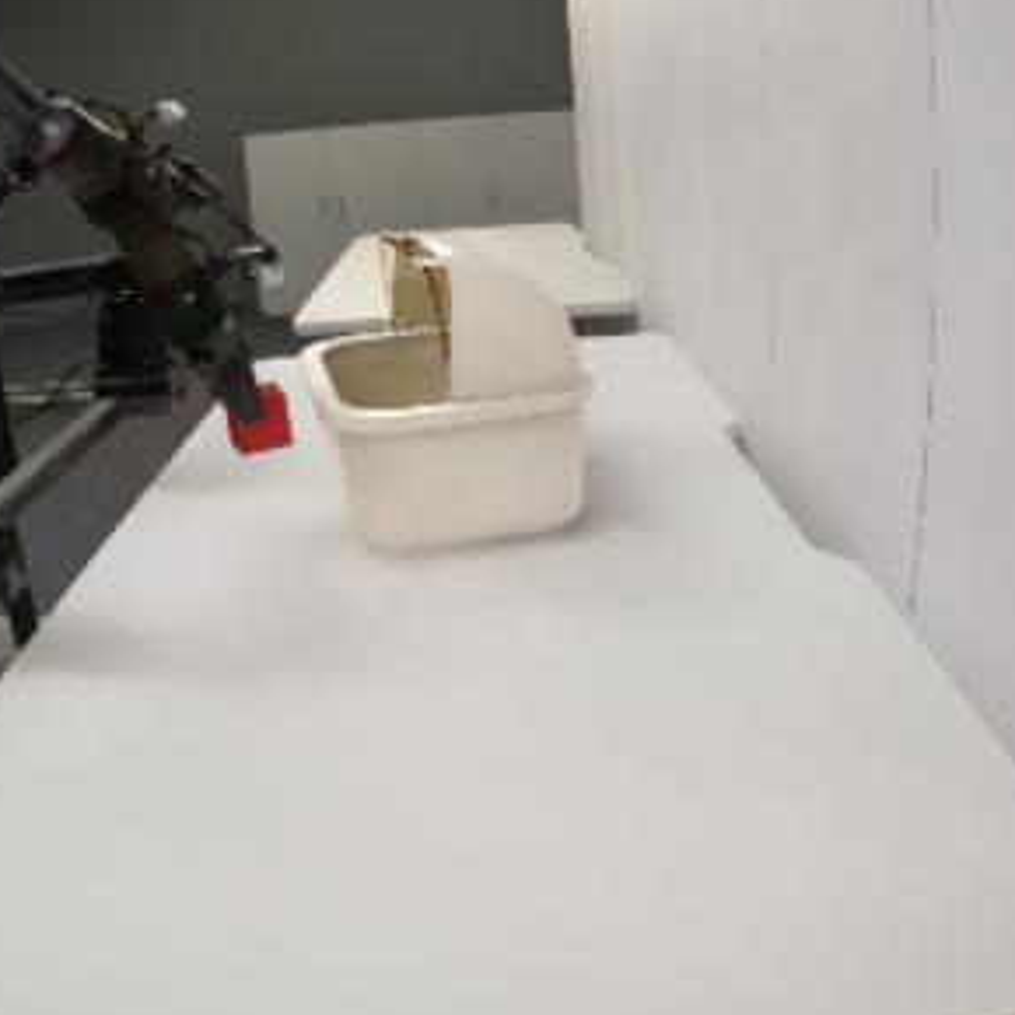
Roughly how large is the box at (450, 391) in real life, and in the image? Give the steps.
Physical size ≈ 31.4 cm
Edge pixels: (425, 231), (475, 542)
Size in pixels = √((475 − 425)² + (542 − 231)²) = 315 px
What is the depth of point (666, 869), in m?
0.492
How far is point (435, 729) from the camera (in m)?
0.644
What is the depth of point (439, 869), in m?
0.509
